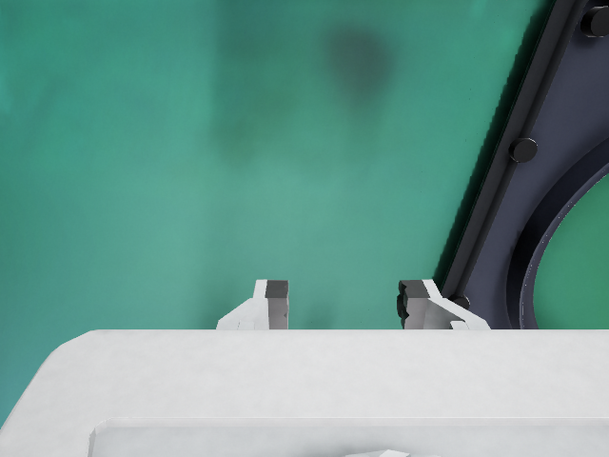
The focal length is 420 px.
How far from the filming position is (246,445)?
10.7 centimetres

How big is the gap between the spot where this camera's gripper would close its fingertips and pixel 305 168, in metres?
0.084

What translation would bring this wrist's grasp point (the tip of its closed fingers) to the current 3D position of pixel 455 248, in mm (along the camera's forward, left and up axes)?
(77, -80, 16)

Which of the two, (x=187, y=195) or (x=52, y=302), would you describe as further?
(x=52, y=302)

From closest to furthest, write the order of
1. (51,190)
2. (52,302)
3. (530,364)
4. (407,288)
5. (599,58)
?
(530,364)
(407,288)
(599,58)
(51,190)
(52,302)

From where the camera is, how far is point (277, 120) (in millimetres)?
235

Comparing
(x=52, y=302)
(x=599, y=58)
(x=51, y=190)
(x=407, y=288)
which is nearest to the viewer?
(x=407, y=288)

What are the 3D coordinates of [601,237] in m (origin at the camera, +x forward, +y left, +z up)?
(0.272, -0.191, -0.006)

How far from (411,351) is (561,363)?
4.5cm

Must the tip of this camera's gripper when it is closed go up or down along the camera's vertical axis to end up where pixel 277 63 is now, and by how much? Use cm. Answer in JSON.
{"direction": "up", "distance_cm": 11.6}

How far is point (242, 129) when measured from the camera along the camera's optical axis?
23.7 cm

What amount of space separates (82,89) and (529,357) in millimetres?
240

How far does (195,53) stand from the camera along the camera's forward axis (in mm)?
220

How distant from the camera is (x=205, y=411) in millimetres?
113

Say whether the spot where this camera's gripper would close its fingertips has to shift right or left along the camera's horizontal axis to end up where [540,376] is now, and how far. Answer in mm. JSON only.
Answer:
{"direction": "right", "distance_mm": 51}

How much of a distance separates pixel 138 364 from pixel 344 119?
0.542 ft

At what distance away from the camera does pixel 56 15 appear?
21.1 centimetres

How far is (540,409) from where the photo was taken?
0.372 ft

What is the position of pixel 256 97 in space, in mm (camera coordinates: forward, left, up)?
(230, 26, 71)

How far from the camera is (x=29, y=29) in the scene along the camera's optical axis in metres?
0.214

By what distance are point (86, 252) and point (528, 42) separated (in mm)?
284

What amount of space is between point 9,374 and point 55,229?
136 millimetres

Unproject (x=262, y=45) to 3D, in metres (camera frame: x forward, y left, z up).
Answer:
(0.218, 0.022, 0.095)

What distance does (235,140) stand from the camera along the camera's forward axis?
0.240 meters

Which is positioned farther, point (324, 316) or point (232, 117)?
point (324, 316)

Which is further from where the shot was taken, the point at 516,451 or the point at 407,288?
the point at 407,288

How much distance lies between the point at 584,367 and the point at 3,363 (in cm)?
35.9
